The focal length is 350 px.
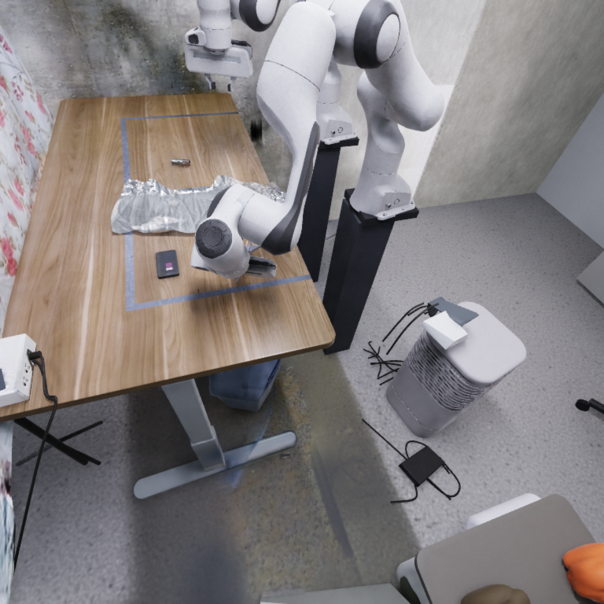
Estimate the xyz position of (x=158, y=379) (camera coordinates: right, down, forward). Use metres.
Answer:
(-0.311, 0.168, 0.751)

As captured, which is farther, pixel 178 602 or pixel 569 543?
pixel 178 602

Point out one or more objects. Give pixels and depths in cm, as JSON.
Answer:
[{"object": "air purifier", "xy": [465, 372], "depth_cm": 115.8}, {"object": "small dark flat block", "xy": [166, 259], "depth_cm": 95.7}, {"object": "black rectangular box", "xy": [411, 466], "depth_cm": 146.8}]

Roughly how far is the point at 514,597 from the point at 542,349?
1428 millimetres

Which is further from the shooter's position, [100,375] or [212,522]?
[212,522]

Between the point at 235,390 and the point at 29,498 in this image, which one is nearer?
the point at 29,498

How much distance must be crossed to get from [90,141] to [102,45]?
45.6 cm

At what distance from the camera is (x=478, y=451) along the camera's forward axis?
5.148 ft

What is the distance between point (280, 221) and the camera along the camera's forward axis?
663 millimetres

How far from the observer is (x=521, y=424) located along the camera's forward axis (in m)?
1.67

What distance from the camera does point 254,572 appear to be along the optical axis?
1240 millimetres

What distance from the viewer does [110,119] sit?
144.9cm

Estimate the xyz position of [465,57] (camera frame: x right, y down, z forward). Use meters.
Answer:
(0.903, -1.355, 1.917)

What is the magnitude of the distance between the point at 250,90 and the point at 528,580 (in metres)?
2.18

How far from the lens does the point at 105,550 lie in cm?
124.5

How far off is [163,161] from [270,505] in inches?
54.45

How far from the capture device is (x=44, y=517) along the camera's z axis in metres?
1.29

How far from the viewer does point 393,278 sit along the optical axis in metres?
2.21
